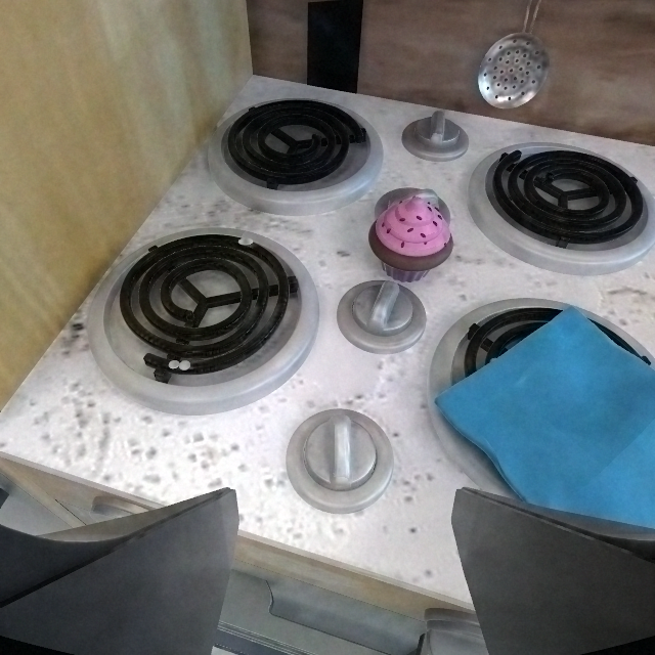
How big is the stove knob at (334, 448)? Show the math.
Real size ≈ 3.6 cm
Endpoints: (314, 428), (366, 480)
Size in pixels = sqrt((366 - 314)^2 + (480 - 428)^2) = 74 px
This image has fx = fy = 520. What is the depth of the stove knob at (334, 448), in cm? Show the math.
Distance from the camera = focal length * real size / size in pixels = 520 * 3.6 / 74 = 25.3 cm
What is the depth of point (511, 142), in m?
0.431
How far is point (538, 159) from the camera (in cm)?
39.1
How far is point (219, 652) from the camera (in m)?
0.730
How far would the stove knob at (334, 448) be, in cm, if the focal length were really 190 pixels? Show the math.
Distance from the camera = focal length * real size / size in pixels = 190 * 3.6 / 74 = 9.2 cm
